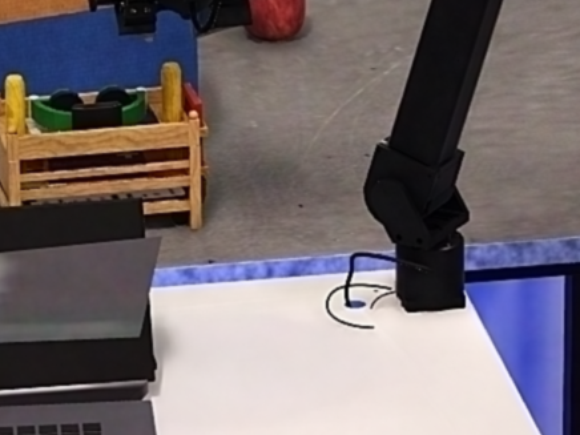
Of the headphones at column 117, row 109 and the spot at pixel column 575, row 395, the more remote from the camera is the spot at pixel column 575, row 395.
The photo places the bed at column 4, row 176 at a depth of 14.6 ft.
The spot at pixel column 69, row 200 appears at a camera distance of 14.7 ft.
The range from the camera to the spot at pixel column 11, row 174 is 14.6 ft.
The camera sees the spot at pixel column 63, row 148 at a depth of 14.6 ft.
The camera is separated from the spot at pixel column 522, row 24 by 16.5 ft.
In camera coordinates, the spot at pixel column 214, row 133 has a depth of 15.5 ft.
